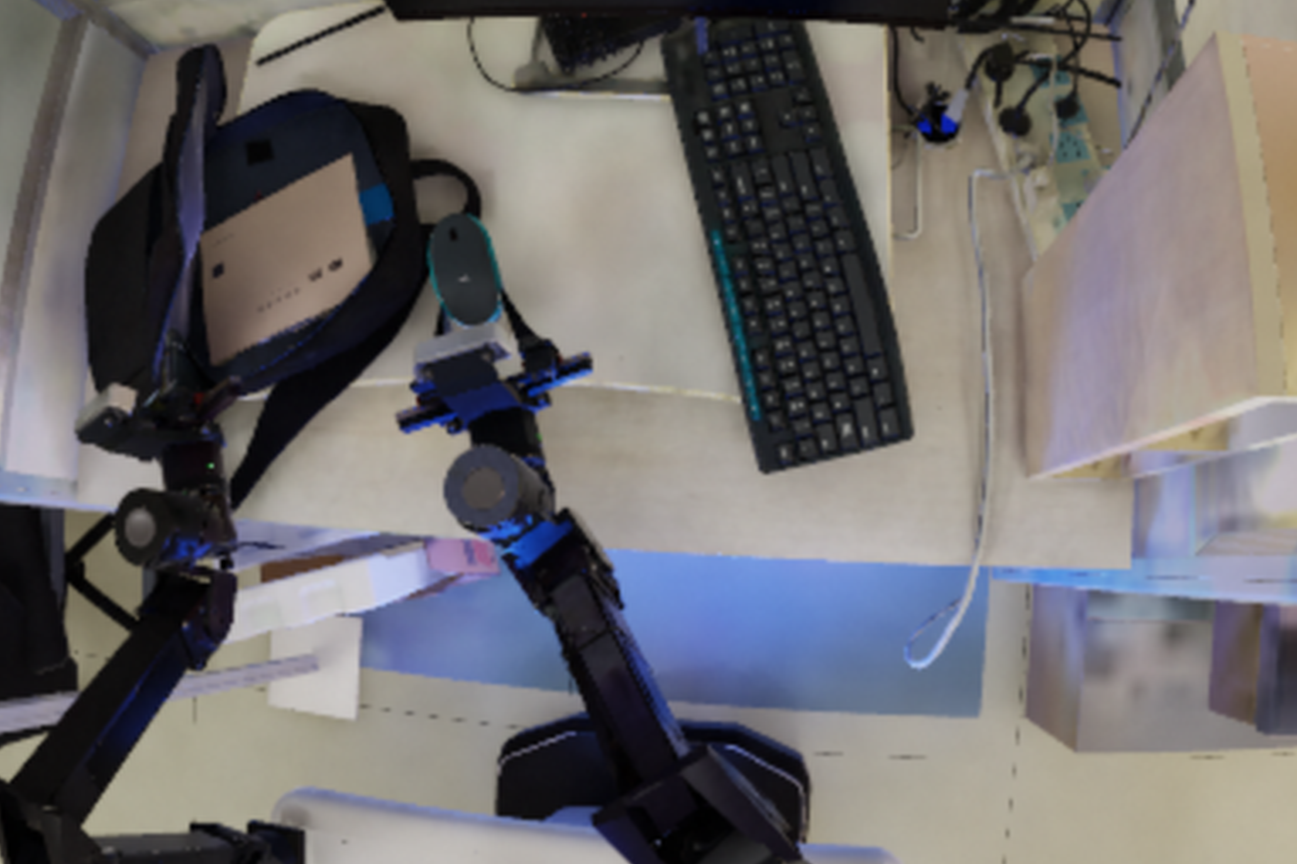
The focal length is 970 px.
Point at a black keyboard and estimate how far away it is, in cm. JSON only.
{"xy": [800, 377], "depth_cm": 87.6}
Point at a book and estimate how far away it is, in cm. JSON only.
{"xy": [323, 238], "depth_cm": 92.3}
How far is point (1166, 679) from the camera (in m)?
1.250
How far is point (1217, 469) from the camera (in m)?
0.733
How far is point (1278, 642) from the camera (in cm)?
103.3
